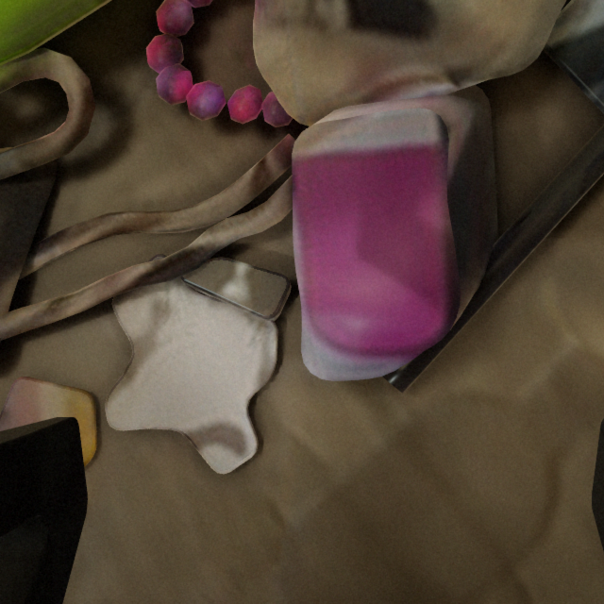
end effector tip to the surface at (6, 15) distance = 131 millimetres
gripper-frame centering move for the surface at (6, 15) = Left by 73 millimetres / up by 55 millimetres
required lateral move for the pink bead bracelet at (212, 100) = Left
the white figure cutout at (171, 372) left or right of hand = Left
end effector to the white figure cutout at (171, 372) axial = 82 millimetres
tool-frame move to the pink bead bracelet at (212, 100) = Left by 29 millimetres / up by 37 millimetres / forward by 95 millimetres
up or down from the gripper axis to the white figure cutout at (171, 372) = Down
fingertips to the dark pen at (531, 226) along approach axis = 87 millimetres
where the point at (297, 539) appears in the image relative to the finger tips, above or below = Below
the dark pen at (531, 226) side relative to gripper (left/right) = Right
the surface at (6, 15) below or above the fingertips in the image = Above
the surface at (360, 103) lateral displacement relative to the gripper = Right by 5 millimetres
